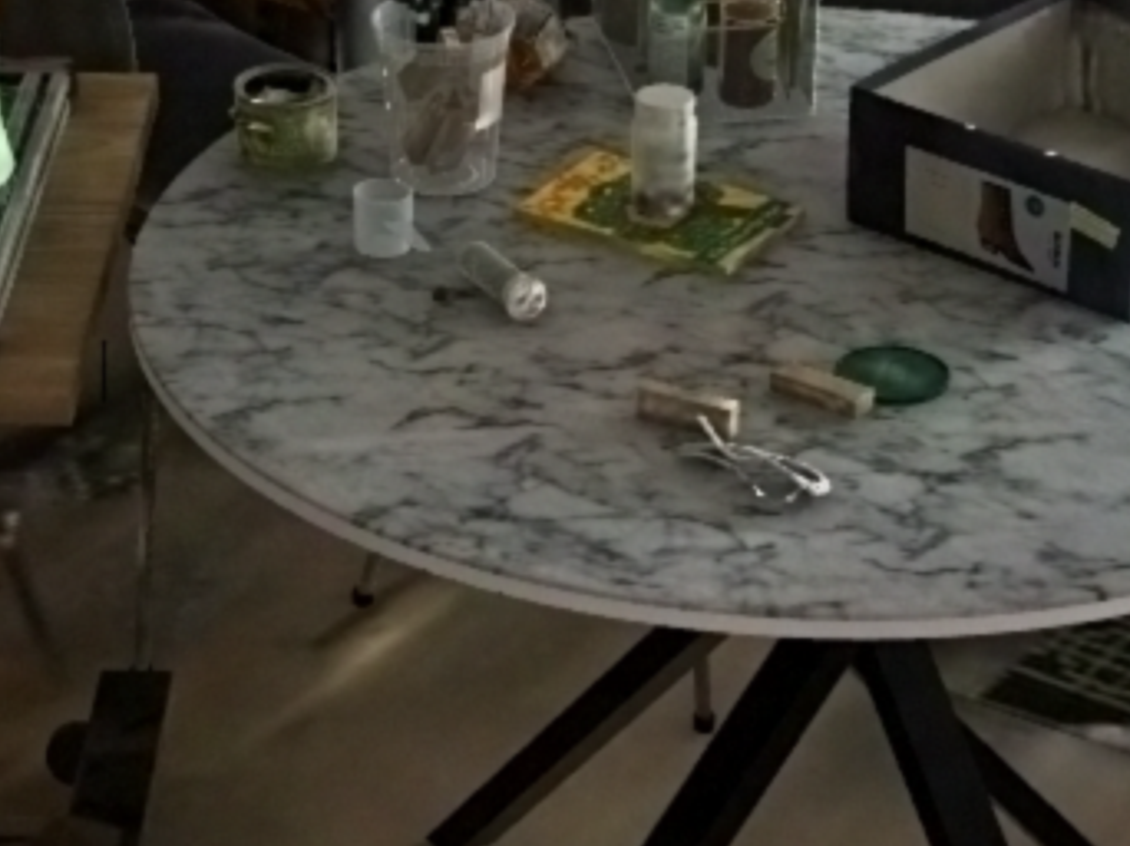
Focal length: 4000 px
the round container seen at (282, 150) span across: 0.08 m
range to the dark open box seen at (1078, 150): 3.31 m
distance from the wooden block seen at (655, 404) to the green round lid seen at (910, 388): 0.19 m
